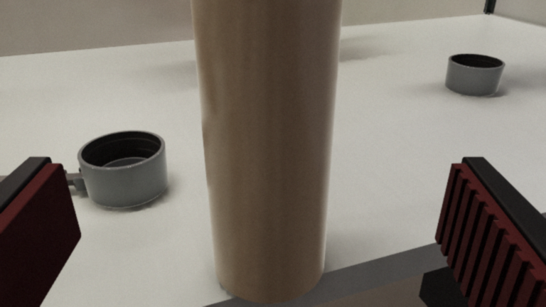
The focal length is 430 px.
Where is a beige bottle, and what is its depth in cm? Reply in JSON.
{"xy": [263, 165], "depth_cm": 16.6}
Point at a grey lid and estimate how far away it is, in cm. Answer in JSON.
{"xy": [127, 167], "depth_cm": 25.7}
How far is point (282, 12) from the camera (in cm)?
13.9
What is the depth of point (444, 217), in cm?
10.0
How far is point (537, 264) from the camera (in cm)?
6.8
